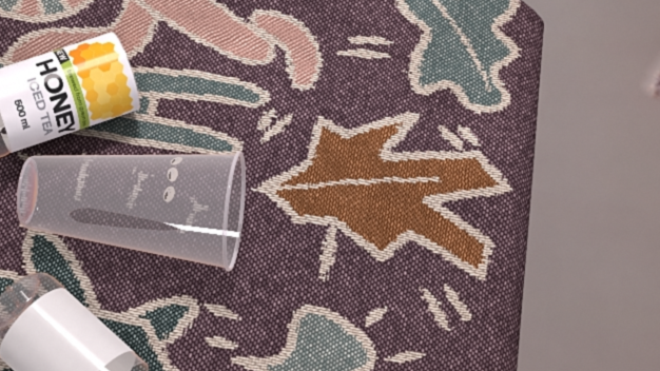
In three-dimensional space, how far apart are pixel (303, 35) and the white label bottle at pixel (72, 351)? Give it in cm. No need to be exact.
=> about 32 centimetres
Depth to the white label bottle at pixel (72, 351), please. Give it in cm. No need to be exact.
=> about 93 centimetres
what is distance of pixel (321, 122) to the camera
Give it in cm. No need to be exact.
=> about 109 centimetres
What is the distance between the camera and the drink bottle at pixel (41, 82)? Give it in cm. No need to be exact.
=> about 102 centimetres
how far is it pixel (169, 16) to the drink bottle at pixel (41, 82)
Give it in cm. No need to be exact.
=> about 14 centimetres
From this vantage point, how far off is pixel (478, 119)? Give it in cm. No need to be exact.
=> about 111 centimetres
If you measured straight from pixel (236, 8) to pixel (321, 122) with a ruler, what would you get? Give it in cm. No need to be exact.
=> about 12 centimetres
How far are pixel (236, 356) and pixel (478, 119) from each other? Give it in cm. No need to be exact.
=> about 26 centimetres
